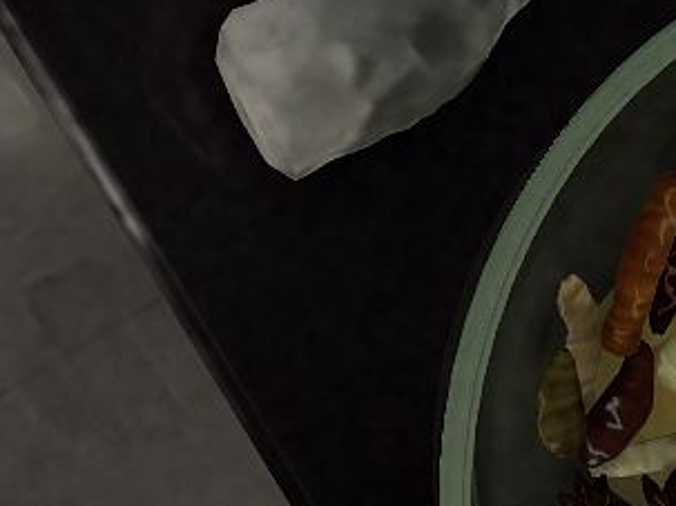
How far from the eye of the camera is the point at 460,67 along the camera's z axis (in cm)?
22.5

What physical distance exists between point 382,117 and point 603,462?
11.0 cm

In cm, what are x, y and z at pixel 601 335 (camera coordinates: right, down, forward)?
(7.0, 2.2, 25.5)

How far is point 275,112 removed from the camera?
218mm

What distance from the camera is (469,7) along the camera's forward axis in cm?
21.9

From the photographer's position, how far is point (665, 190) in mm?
242

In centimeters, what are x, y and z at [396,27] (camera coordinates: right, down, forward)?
(1.3, -5.2, 21.9)

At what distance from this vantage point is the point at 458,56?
0.734ft

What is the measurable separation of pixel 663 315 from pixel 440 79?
0.092m

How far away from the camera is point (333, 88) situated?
0.217 m

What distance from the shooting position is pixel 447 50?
0.223 meters

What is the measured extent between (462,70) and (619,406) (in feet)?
0.324

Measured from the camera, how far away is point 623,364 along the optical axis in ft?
0.847
